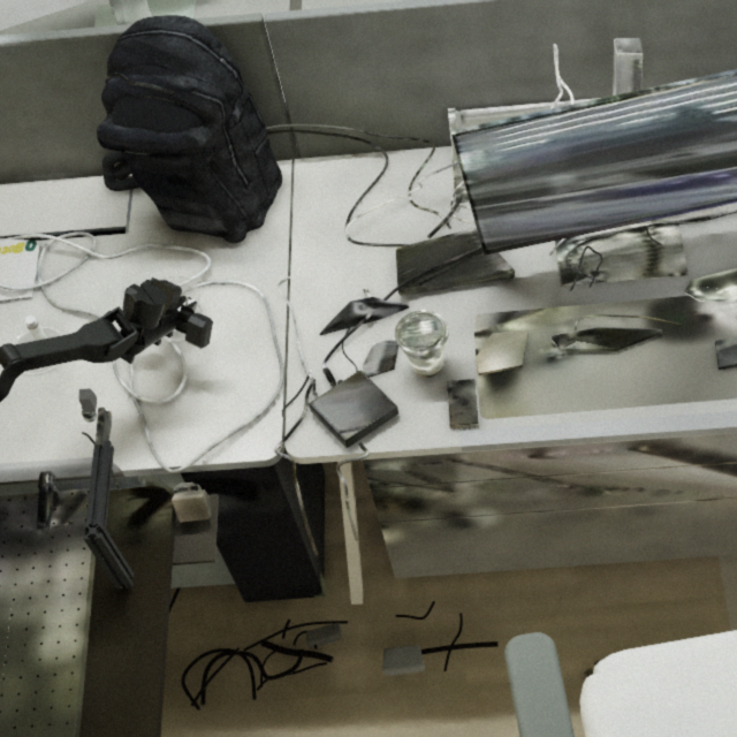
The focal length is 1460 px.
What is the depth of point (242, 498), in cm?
299.0
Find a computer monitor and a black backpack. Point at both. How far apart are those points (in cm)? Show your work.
Computer monitor: pixel (565, 169), depth ~ 272.8 cm
Black backpack: pixel (191, 134), depth ~ 281.1 cm
Gap in the image plane ~ 72.0 cm
Depth gap = 281.1 - 272.8 = 8.3 cm
Total distance = sqrt(gap in the image plane**2 + depth gap**2) = sqrt(72.0**2 + 8.3**2) = 72.5 cm
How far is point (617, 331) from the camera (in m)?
2.851
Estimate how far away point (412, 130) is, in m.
3.154
